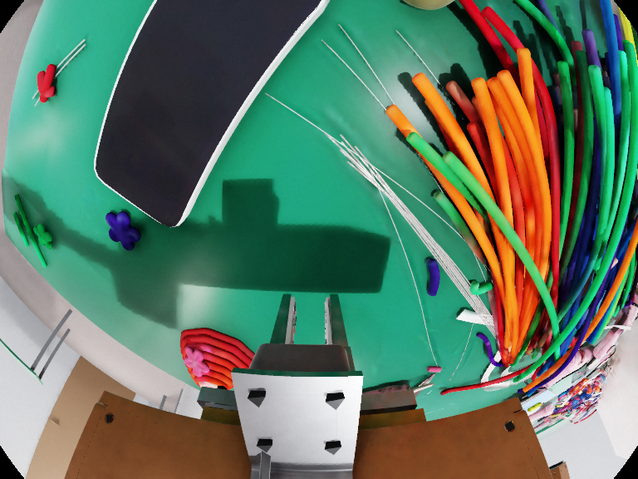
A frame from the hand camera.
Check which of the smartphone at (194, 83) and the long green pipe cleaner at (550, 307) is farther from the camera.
long green pipe cleaner
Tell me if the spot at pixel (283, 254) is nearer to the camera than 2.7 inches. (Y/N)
N
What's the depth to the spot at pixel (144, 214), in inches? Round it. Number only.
6
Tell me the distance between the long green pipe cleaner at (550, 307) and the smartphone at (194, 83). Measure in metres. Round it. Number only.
0.24
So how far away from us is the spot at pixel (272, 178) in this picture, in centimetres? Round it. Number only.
13
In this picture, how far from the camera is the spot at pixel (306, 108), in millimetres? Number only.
112
